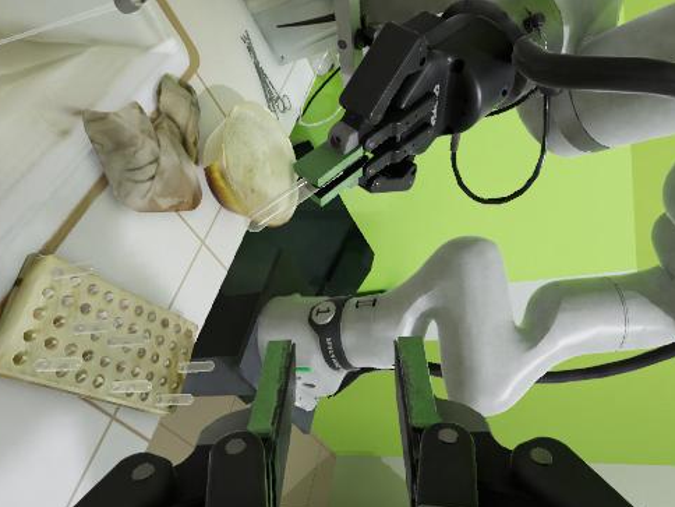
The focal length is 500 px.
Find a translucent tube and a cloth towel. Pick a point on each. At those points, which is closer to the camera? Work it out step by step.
Translucent tube: pixel (258, 219), depth ~ 28.9 cm
Cloth towel: pixel (162, 161), depth ~ 63.0 cm
Depths: 28.9 < 63.0
Answer: translucent tube
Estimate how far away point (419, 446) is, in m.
0.12
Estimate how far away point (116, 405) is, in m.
0.56
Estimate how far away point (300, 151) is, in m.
1.12
